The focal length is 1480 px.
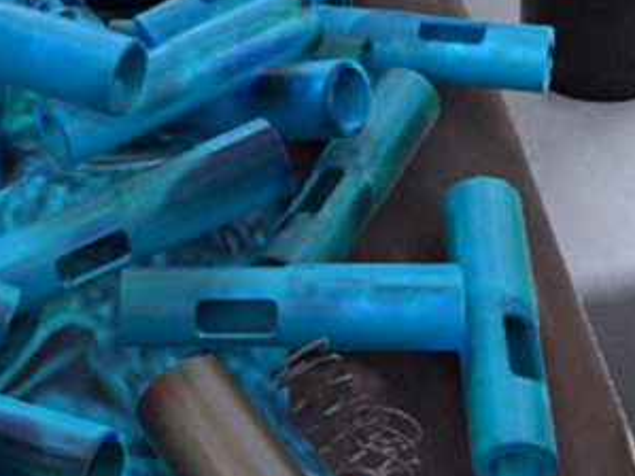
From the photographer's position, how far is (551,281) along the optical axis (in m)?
0.578

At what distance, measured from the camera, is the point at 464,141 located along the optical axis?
62.0cm

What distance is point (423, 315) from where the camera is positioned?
1.648 feet

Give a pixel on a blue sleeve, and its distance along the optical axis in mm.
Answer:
(506, 279), 520 mm

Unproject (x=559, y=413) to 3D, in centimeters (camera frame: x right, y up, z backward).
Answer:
(8.4, -6.1, -52.5)

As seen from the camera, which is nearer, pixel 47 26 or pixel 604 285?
pixel 47 26

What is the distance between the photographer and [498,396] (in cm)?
48.8

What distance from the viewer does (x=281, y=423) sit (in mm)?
516

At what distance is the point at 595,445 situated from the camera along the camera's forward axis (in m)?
0.522

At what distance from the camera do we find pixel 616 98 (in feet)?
3.744

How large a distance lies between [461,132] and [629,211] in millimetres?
471

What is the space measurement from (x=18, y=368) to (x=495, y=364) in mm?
160

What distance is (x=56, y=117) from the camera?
531mm

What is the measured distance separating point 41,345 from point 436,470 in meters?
0.140

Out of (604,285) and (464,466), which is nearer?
(464,466)

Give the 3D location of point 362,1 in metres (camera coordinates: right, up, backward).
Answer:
(0.021, 0.109, -0.681)
